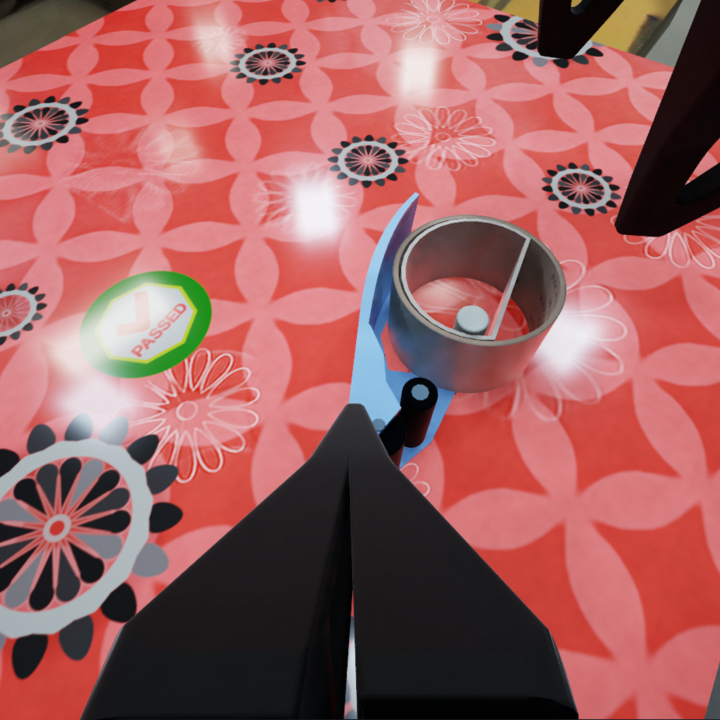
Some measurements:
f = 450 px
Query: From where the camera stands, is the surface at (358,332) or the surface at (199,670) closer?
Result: surface at (199,670)
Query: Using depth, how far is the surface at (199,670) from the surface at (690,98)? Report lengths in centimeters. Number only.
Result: 11.6
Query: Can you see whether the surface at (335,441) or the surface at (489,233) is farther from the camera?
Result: surface at (489,233)
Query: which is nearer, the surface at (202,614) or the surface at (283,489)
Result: surface at (202,614)
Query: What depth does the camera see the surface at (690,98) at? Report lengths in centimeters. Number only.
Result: 8.3
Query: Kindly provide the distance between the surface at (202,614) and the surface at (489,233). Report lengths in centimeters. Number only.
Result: 22.6
